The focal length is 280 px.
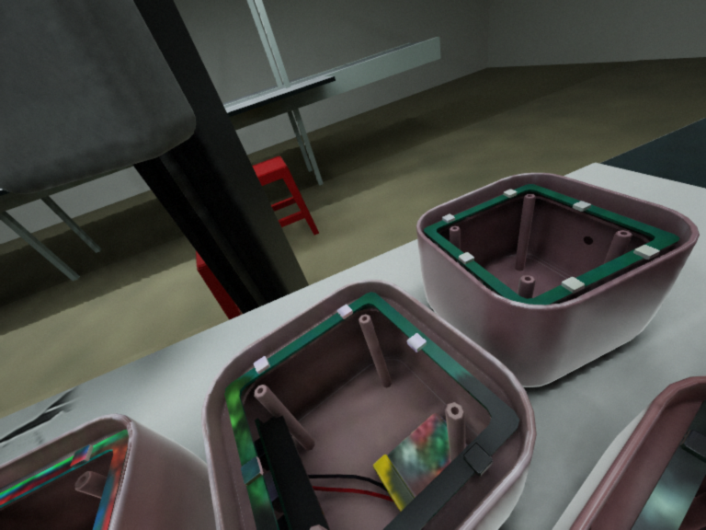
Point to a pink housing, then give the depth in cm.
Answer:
(531, 291), 10.6 cm

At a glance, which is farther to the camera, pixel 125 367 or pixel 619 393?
pixel 125 367

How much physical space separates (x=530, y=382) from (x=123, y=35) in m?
0.336

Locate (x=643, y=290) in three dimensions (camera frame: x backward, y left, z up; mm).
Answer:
(-98, -101, -9)

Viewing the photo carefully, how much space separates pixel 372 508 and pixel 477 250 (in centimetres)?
14.5

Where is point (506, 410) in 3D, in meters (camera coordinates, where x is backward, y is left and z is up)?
(-0.075, -0.041, -0.039)

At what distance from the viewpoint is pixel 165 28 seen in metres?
0.305

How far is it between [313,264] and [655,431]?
150.4 centimetres

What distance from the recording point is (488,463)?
0.066 meters

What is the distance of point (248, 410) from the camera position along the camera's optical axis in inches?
4.58

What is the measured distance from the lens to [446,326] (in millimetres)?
94

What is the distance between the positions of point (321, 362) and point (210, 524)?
0.228 feet

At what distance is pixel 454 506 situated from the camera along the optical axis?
0.066 m

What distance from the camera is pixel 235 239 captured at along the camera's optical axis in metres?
0.424

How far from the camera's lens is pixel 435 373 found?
0.414 feet

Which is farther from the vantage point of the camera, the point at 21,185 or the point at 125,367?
the point at 21,185

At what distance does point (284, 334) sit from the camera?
0.115 meters
